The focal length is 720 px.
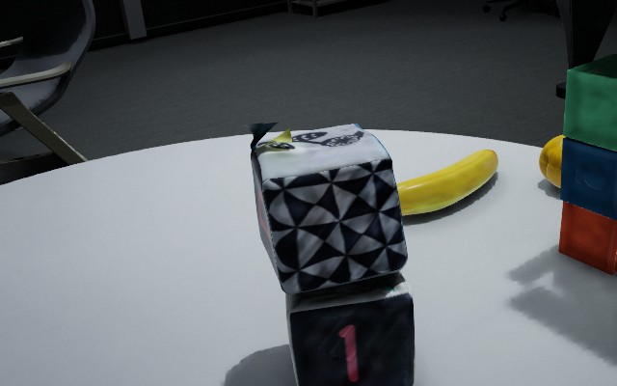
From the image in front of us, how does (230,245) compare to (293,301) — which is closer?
(293,301)

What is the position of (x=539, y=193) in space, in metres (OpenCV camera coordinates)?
(0.231, 0.000, 0.718)

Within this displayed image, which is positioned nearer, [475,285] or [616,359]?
[616,359]

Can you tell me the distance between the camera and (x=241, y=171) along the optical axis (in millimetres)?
849

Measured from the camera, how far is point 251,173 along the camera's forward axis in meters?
0.840

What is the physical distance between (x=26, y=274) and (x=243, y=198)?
0.232 m

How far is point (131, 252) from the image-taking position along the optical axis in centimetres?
68.7

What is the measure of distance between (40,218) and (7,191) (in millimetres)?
112

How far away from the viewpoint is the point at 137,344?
0.549 metres

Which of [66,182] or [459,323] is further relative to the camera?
[66,182]

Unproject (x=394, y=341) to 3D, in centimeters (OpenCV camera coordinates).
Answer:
(5.4, 9.2, 44.4)

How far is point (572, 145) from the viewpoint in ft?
1.824

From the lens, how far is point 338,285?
1.467 ft

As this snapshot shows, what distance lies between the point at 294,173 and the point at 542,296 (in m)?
0.252

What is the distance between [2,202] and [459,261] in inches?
21.07

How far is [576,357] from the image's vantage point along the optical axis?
1.591ft

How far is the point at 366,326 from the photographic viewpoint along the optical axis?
44.0 centimetres
